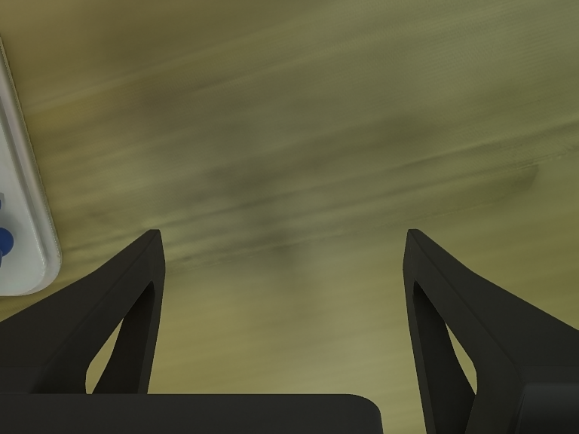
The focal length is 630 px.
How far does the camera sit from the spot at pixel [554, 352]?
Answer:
About 4.0 inches
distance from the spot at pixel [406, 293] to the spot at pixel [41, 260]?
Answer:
About 8.3 inches
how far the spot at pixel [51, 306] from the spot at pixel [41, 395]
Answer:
About 1.1 inches
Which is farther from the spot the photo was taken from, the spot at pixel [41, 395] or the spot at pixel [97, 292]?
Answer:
The spot at pixel [97, 292]
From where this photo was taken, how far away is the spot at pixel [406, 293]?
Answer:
About 6.7 inches
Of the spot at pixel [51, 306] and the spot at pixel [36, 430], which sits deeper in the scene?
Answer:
The spot at pixel [51, 306]
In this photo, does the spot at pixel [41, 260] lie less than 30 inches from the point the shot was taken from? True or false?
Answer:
True
